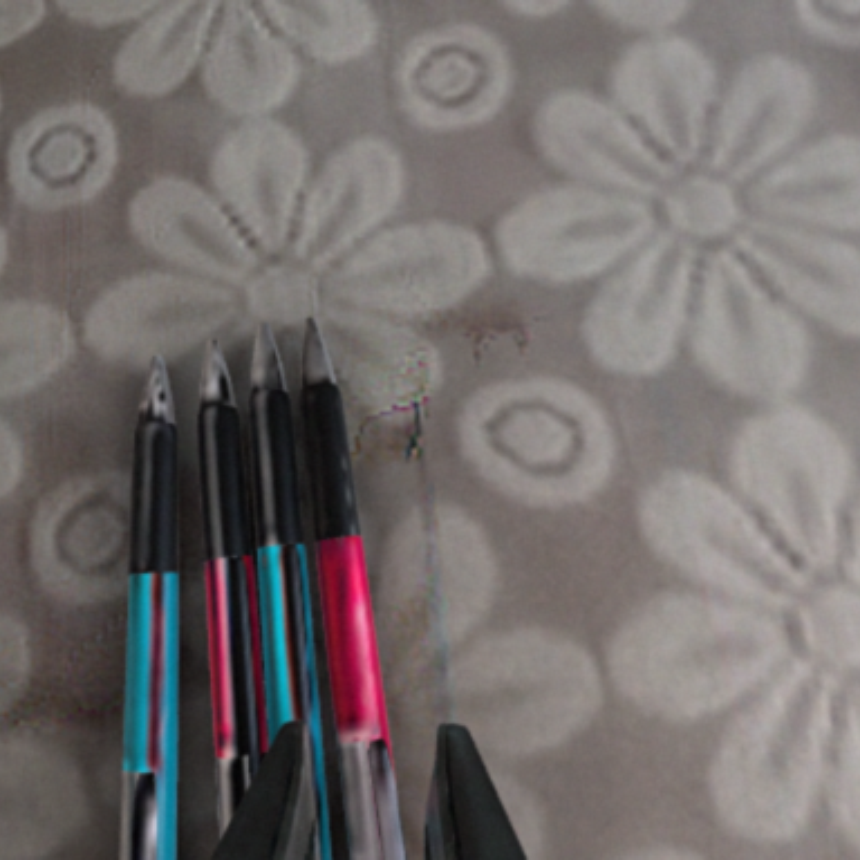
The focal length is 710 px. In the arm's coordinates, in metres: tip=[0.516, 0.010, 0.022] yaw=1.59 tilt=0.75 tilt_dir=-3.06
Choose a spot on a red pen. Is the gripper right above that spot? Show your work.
Red pen: at (242, 735)
Going straight down, the gripper lands at: (385, 712)
Error right in the image: about -0.027 m
Error up in the image: about -0.004 m
Image right, in the arm's axes = (cos(yaw), sin(yaw)) = (cos(1.59), sin(1.59)) = (-0.019, 1.000)
Image up, in the arm's axes = (-sin(yaw), cos(yaw)) = (-1.000, -0.019)
Move = error right * image right + error up * image up = -0.027 * (-0.019, 1.000) + (-0.004) * (-1.000, -0.019) = (0.005, -0.027) m
New position = tip + move = (0.516, 0.010) + (0.005, -0.027) = (0.521, -0.017) m
Length of the move = sqrt(0.005^2 + (-0.027)^2) = 0.027 m
Lined up (within 0.02 m)? 0.027 >= 0.02, so no
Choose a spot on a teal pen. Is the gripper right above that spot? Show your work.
Teal pen: at (142, 672)
Going straight down, the gripper lands at: (385, 712)
Error right in the image: about -0.048 m
Error up in the image: about 0.008 m
Image right, in the arm's axes = (cos(yaw), sin(yaw)) = (cos(1.59), sin(1.59)) = (-0.019, 1.000)
Image up, in the arm's axes = (-sin(yaw), cos(yaw)) = (-1.000, -0.019)
Move = error right * image right + error up * image up = -0.048 * (-0.019, 1.000) + 0.008 * (-1.000, -0.019) = (-0.007, -0.048) m
New position = tip + move = (0.516, 0.010) + (-0.007, -0.048) = (0.509, -0.038) m
Length of the move = sqrt((-0.007)^2 + (-0.048)^2) = 0.049 m
Lined up (within 0.02 m)? 0.049 >= 0.02, so no
